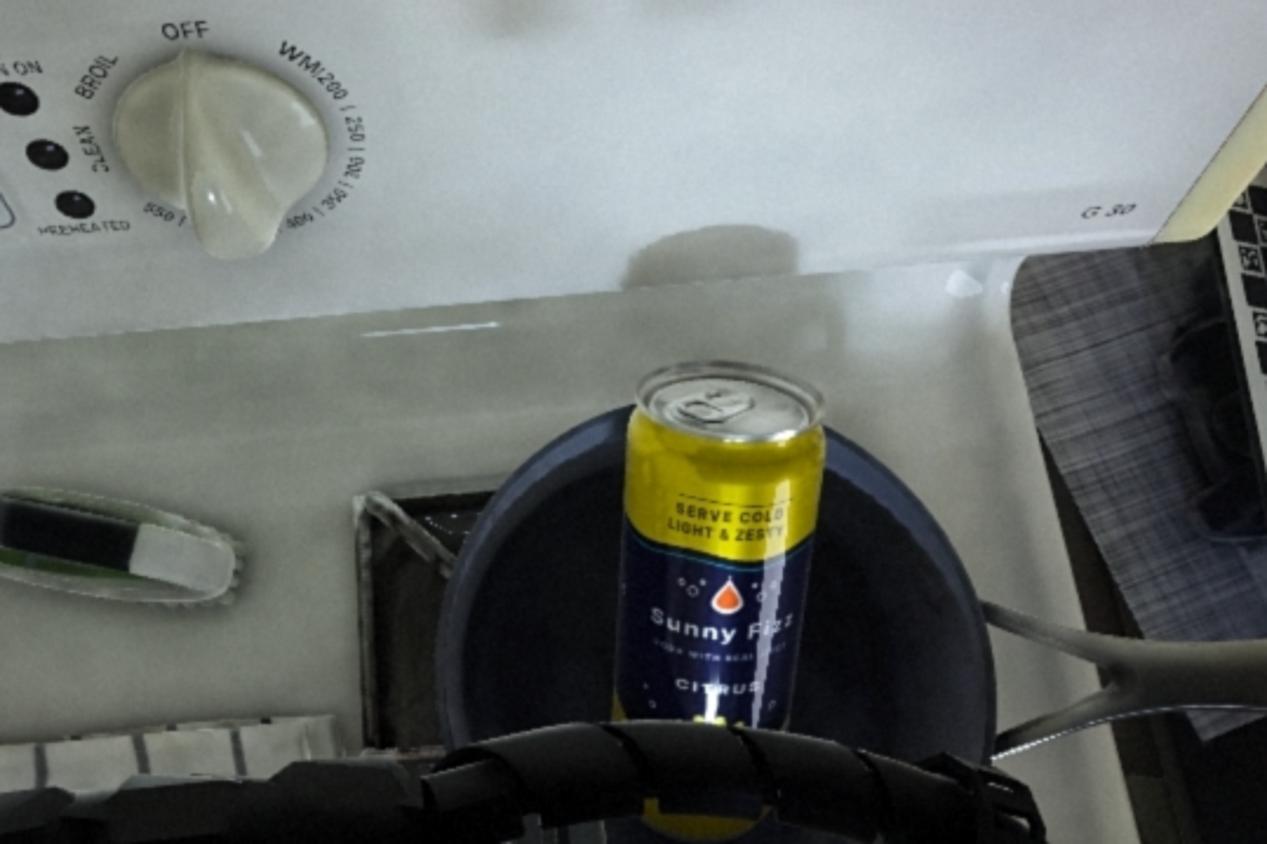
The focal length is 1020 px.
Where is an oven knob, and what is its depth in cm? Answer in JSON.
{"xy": [196, 151], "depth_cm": 23.1}
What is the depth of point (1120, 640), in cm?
29.6
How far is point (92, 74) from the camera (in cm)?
23.6
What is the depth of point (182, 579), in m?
0.375
